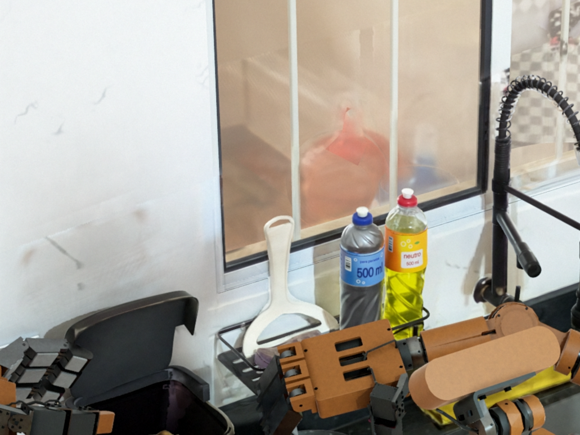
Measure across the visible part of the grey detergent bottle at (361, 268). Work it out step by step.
Real size ≈ 6.6 cm
Edge pixels: (339, 268), (384, 268)
Size in pixels = 384 - 339 = 45 px
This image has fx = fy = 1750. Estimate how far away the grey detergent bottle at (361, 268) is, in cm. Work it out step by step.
Depth = focal length × real size / size in pixels = 1750 × 6.6 / 45 = 256.7 cm
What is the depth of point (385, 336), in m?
2.349
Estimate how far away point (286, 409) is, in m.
2.290
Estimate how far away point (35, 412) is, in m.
2.142
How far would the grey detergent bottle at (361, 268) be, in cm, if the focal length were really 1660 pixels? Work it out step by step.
Depth = focal length × real size / size in pixels = 1660 × 6.6 / 45 = 243.5 cm
